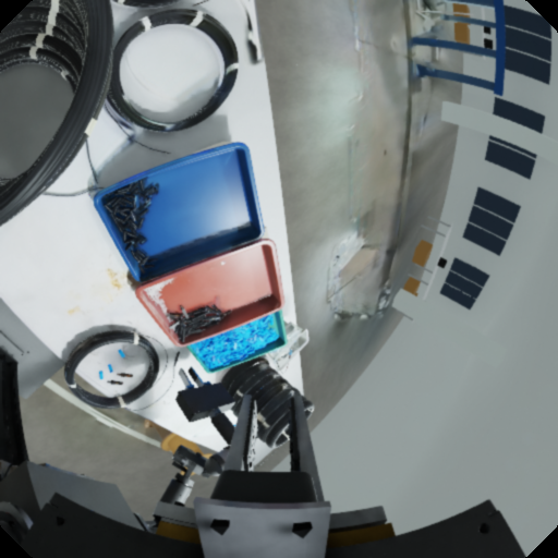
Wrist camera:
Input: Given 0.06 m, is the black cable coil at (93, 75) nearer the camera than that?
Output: No
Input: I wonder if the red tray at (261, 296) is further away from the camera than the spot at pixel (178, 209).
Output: Yes
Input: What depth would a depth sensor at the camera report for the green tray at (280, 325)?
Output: 0.851 m
